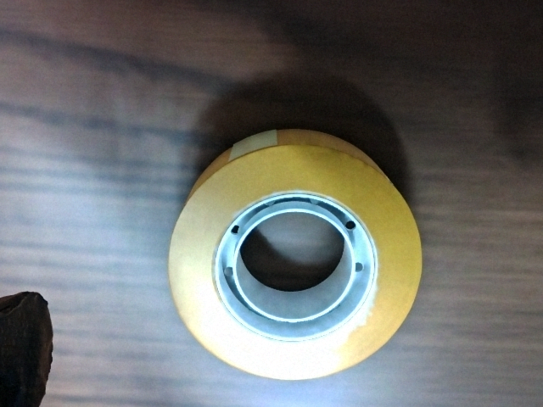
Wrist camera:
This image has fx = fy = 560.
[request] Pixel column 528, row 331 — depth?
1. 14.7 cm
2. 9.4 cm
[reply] 1.
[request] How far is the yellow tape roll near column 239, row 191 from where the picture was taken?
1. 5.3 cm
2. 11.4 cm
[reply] 2.
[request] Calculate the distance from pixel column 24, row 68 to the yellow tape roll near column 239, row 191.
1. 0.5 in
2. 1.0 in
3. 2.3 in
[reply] 3.
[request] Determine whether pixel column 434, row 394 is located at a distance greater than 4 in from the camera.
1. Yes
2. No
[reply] 1.
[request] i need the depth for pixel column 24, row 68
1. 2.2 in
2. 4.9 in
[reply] 2.
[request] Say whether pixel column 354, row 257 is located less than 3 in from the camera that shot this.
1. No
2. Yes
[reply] 1.
